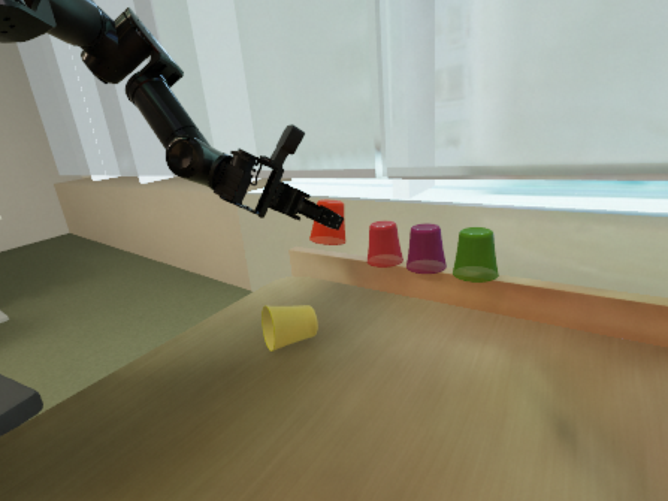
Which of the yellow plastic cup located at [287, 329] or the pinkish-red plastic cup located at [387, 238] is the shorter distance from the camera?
The yellow plastic cup
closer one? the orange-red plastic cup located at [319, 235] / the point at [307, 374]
The point at [307, 374]
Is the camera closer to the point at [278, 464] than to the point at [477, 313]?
Yep
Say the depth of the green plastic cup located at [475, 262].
67.5 cm
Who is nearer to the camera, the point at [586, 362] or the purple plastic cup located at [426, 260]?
The point at [586, 362]
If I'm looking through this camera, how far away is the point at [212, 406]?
51.0 cm
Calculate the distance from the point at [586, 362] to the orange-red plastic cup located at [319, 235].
46.7 cm
